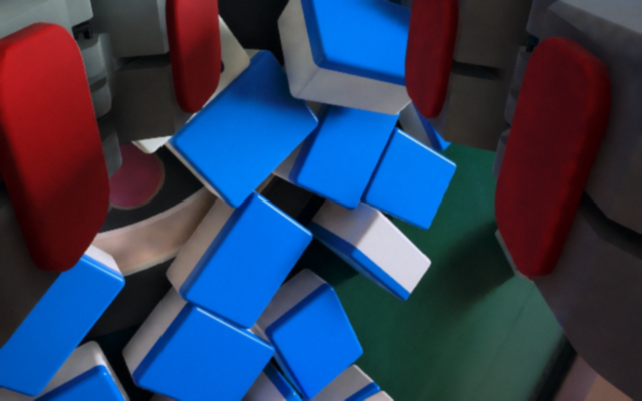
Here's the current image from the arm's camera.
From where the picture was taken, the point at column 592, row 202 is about 0.062 m away.
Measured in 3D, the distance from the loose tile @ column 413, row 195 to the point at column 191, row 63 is 0.132 m.
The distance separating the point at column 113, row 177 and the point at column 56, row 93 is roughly 0.114 m.
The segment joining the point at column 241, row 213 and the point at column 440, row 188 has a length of 0.099 m.
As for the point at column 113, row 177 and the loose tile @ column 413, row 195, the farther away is the loose tile @ column 413, row 195.
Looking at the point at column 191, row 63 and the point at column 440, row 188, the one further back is the point at column 440, row 188.
